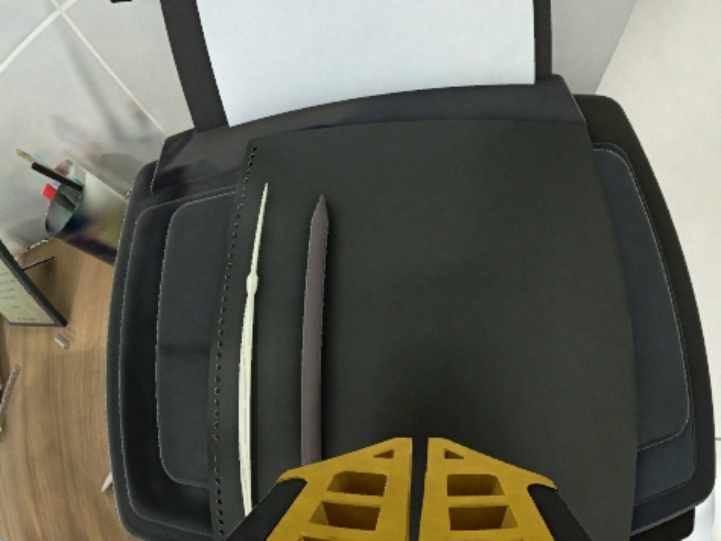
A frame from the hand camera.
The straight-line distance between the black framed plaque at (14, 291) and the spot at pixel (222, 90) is 450 mm.
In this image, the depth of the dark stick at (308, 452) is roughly 136 mm.
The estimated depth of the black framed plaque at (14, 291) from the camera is 336 mm.
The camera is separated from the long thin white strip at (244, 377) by 158 mm.
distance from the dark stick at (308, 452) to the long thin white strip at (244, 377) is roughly 47 mm
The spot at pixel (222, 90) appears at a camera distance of 208 mm.
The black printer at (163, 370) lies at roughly 174 mm from the camera.
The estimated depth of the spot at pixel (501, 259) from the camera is 155 mm.
